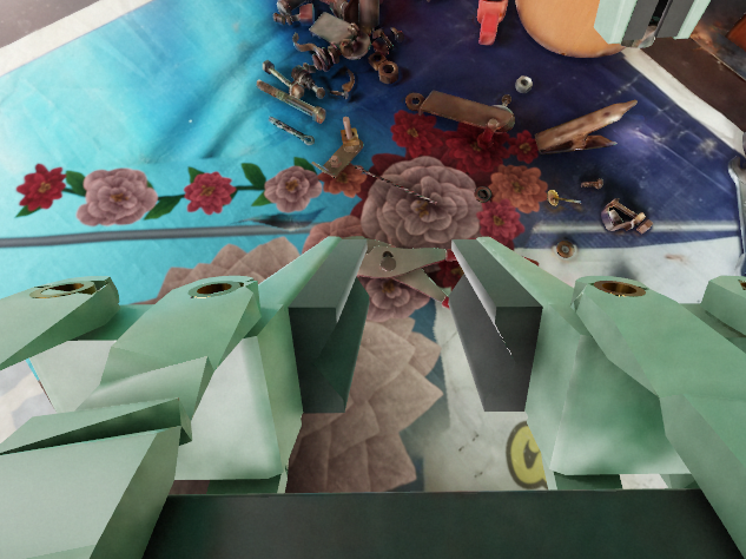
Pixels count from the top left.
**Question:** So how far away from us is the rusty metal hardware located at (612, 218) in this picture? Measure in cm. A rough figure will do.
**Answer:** 27 centimeters

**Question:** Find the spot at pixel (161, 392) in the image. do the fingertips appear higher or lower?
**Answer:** higher

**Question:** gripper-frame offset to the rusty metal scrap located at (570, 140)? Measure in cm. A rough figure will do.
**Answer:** right 14 centimeters; up 5 centimeters; forward 21 centimeters

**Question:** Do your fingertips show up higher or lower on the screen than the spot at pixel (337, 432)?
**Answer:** higher

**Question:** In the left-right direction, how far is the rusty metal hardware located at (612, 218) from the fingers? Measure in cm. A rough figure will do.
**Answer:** right 17 centimeters

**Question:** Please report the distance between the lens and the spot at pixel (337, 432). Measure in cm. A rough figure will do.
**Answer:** 22 centimeters

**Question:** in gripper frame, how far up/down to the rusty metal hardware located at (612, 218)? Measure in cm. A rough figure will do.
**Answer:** down 1 centimeter

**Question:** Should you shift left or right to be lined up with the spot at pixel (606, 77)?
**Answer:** right

